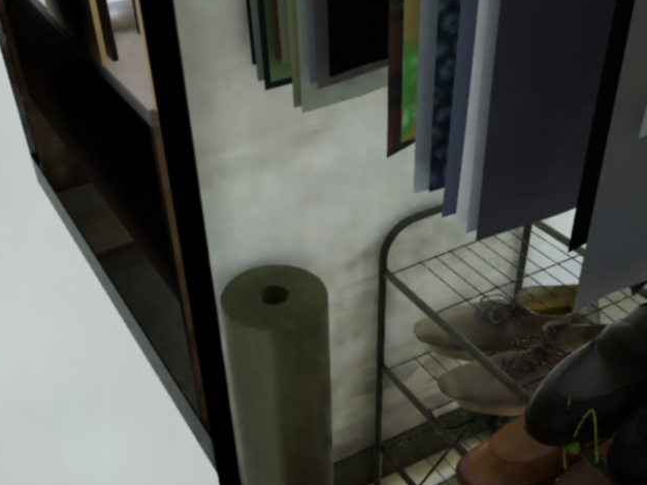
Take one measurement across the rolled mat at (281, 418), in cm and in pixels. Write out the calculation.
True span ≈ 13.9 cm
Opposite edges: (236, 421), (332, 415)
Span in pixels = √((332 − 236)² + (421 − 415)²) = 96 px
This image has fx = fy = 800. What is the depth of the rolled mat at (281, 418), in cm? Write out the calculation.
Depth = focal length × true span / span in pixels = 800 × 13.9 / 96 = 115.8 cm
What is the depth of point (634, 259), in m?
0.559
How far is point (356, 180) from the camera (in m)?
1.113
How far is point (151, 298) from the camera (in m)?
2.047
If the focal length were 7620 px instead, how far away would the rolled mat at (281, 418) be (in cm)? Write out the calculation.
Depth = focal length × true span / span in pixels = 7620 × 13.9 / 96 = 1103.3 cm
